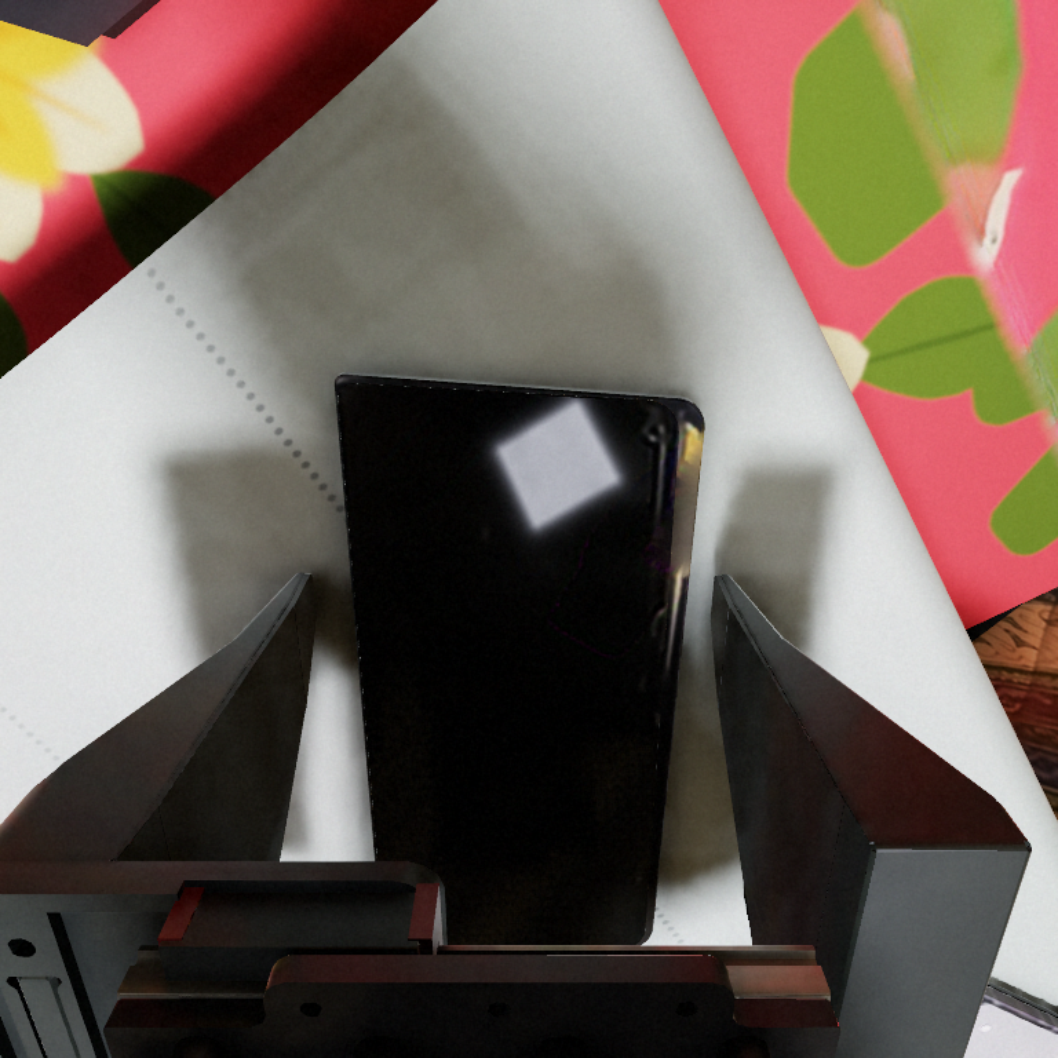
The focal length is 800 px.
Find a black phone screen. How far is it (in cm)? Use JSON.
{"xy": [561, 646], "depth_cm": 17.4}
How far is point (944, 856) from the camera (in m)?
0.100
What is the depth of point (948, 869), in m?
0.101
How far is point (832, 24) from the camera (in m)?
0.286
